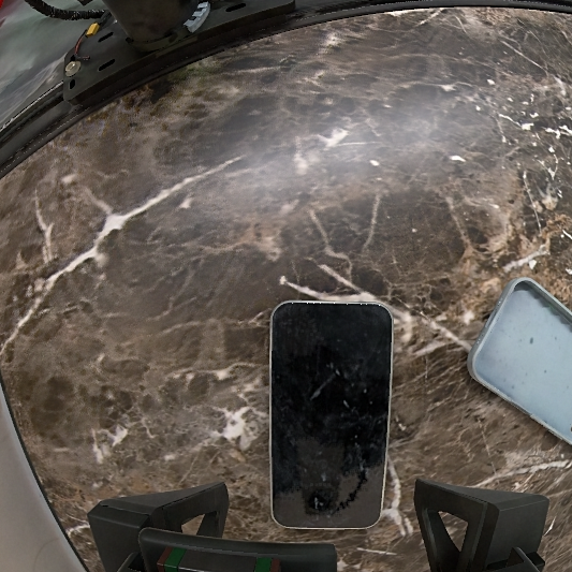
depth of the spot at (334, 12): 222 mm
the light blue phone case at (513, 354)–the black phone at (308, 371) distance: 133 mm
the black phone at (308, 371) camera depth: 194 mm
measured depth of the light blue phone case at (513, 354): 186 mm
distance camera to the spot at (418, 55): 210 mm
the spot at (385, 459) distance to camera: 185 mm
range the spot at (195, 414) to the spot at (385, 459): 123 mm
